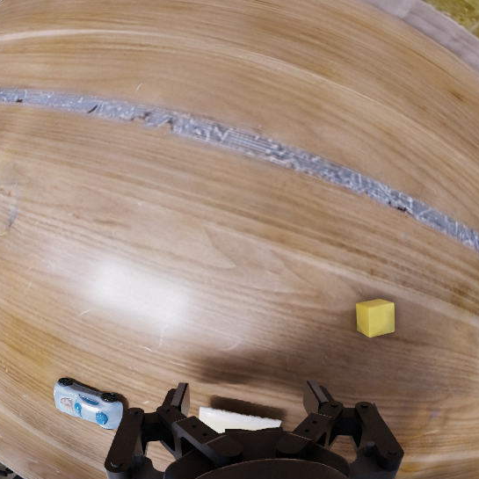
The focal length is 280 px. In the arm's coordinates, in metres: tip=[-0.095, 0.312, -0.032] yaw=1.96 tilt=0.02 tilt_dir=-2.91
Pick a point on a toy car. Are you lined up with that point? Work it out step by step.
Toy car: pixel (87, 399)
Going straight down, the gripper lands at: (244, 376)
Gap right in the image ≈ -0.138 m
Gap up in the image ≈ -0.026 m
Image right, in the arm's axes = (cos(yaw), sin(yaw)) = (cos(1.96), sin(1.96)) = (-0.379, 0.925)
Image up, in the arm's axes = (-sin(yaw), cos(yaw)) = (-0.925, -0.379)
Move = gap right × image right + gap up × image up = -0.138 × (-0.379, 0.925) + (-0.026) × (-0.925, -0.379) = (0.076, -0.118) m
New position = tip + move = (-0.095, 0.312) + (0.076, -0.118) = (-0.019, 0.194) m
Distance to move = √(0.076² + (-0.118)²) = 0.140 m
Lined up (within 0.02 m)? 0.140 ≥ 0.02, so no
